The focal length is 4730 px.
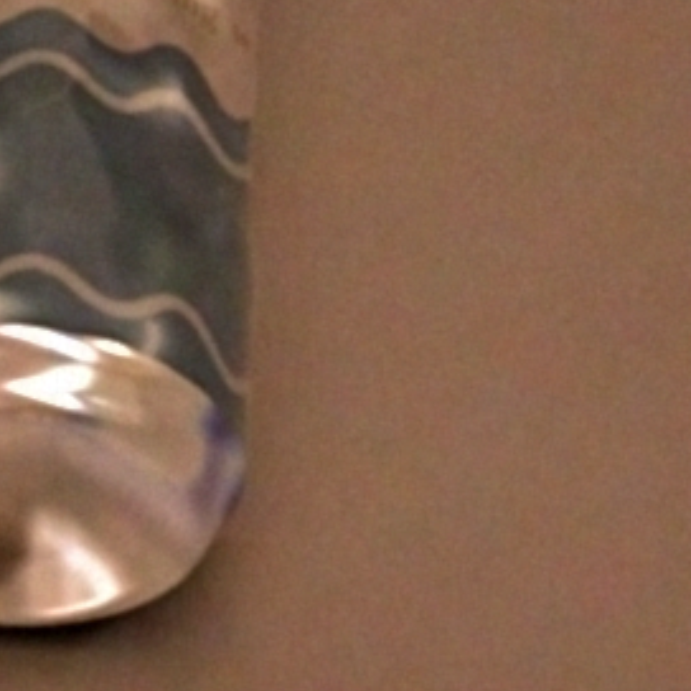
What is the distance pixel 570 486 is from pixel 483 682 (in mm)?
31

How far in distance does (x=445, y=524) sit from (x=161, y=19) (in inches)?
2.81

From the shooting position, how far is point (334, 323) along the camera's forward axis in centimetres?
59.0

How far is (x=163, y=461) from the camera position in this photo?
0.526 meters

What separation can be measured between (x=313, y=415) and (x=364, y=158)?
41 mm

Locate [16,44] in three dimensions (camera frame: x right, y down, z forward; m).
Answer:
(-0.038, -0.035, 0.545)

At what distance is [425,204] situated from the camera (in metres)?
0.603

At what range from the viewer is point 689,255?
0.602 metres

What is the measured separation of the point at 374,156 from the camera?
0.607 m

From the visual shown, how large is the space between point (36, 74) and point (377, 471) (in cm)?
7.1

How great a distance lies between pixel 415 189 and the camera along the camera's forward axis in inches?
23.78

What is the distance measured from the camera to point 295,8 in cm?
62.0

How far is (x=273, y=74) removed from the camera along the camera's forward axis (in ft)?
2.011

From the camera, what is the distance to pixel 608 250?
0.601 metres

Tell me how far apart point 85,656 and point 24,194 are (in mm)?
60

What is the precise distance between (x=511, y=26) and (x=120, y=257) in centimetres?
10.9

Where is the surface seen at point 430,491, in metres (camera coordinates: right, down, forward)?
(0.010, 0.018, 0.576)

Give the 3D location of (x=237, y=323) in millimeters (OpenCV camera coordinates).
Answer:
(-12, -2, 541)
